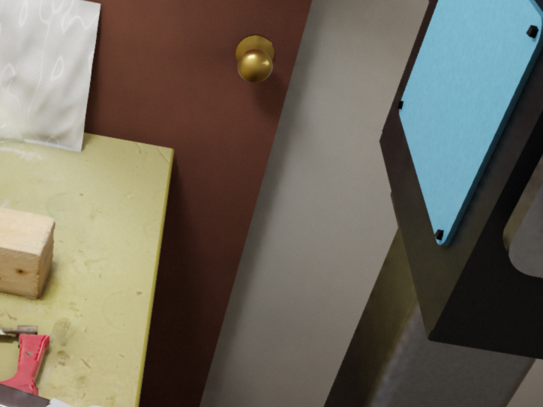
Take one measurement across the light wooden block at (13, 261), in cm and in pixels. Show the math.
Physical size ≈ 10.9 cm
Edges: (7, 293), (23, 211)
Apparent size = sqrt((23 - 7)^2 + (293 - 211)^2) = 84 px
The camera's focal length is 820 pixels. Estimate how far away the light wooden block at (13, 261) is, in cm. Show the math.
Distance from the camera = focal length * physical size / apparent size = 820 * 10.9 / 84 = 106.4 cm
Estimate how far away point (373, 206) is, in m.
1.502
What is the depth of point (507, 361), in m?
0.709
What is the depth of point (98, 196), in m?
1.258
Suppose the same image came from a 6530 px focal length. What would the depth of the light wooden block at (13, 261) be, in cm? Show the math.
Distance from the camera = focal length * physical size / apparent size = 6530 * 10.9 / 84 = 847.3 cm
